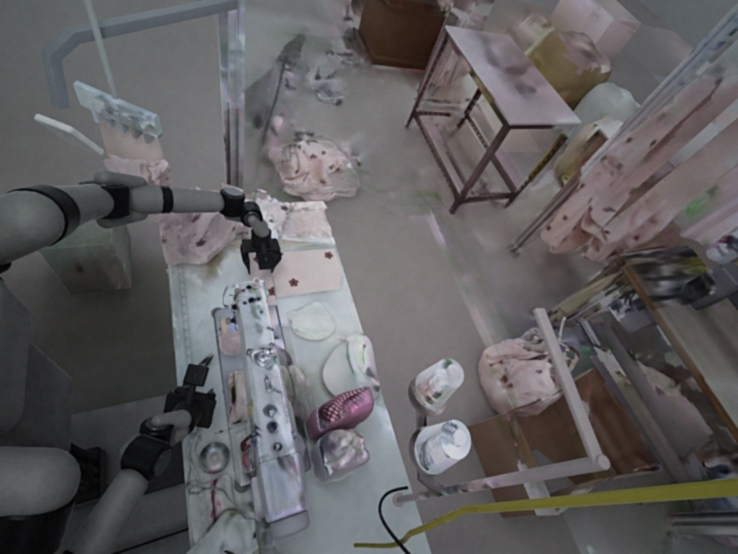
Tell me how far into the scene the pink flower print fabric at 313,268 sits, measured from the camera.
4.3 ft
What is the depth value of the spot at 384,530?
3.1 ft
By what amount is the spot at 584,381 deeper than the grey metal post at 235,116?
2.3 ft
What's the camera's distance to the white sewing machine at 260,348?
2.9 ft
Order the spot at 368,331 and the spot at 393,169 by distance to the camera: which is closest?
the spot at 368,331
